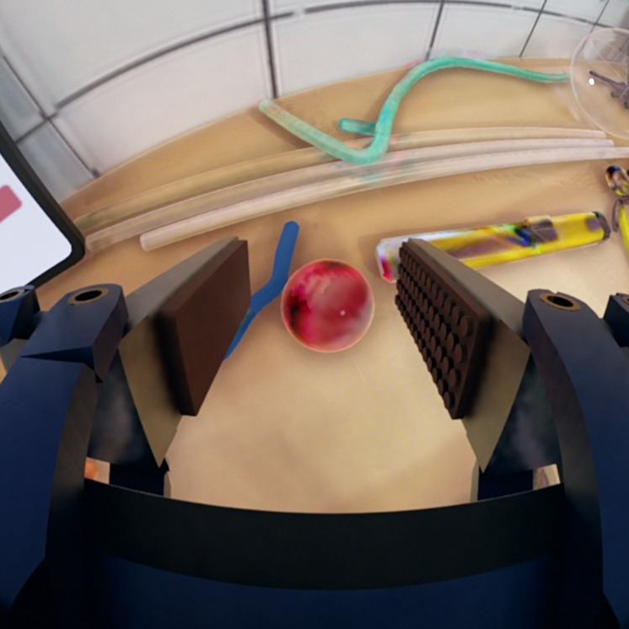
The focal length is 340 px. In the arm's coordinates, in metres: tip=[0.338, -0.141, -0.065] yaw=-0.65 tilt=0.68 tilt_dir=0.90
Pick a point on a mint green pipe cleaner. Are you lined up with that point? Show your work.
Mint green pipe cleaner: at (300, 129)
Where the gripper would land if lowered vertically: (321, 294)
Error right in the image ~ -0.009 m
Error up in the image ~ 0.070 m
Image right, in the arm's axes = (cos(yaw), sin(yaw)) = (cos(-0.65), sin(-0.65)) = (0.796, -0.605)
Image up, in the arm's axes = (-sin(yaw), cos(yaw)) = (0.605, 0.796)
Move = error right * image right + error up * image up = -0.009 * (0.796, -0.605) + 0.070 * (0.605, 0.796) = (0.035, 0.061) m
Goal = tip + move = (0.338, -0.141) + (0.035, 0.061) = (0.373, -0.080) m
Length of the move = sqrt(0.035**2 + 0.061**2) = 0.070 m
Lined up (within 0.02 m)? 0.070 >= 0.02, so no
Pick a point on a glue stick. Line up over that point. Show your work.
Glue stick: at (86, 224)
Where the gripper would land if lowered vertically: (321, 294)
Error right in the image ~ -0.104 m
Error up in the image ~ 0.030 m
Image right, in the arm's axes = (cos(yaw), sin(yaw)) = (cos(-0.65), sin(-0.65)) = (0.796, -0.605)
Image up, in the arm's axes = (-sin(yaw), cos(yaw)) = (0.605, 0.796)
Move = error right * image right + error up * image up = -0.104 * (0.796, -0.605) + 0.030 * (0.605, 0.796) = (-0.065, 0.087) m
Goal = tip + move = (0.338, -0.141) + (-0.065, 0.087) = (0.273, -0.054) m
Length of the move = sqrt((-0.065)**2 + 0.087**2) = 0.109 m
Lined up to begin with (within 0.02 m)? 0.109 >= 0.02, so no
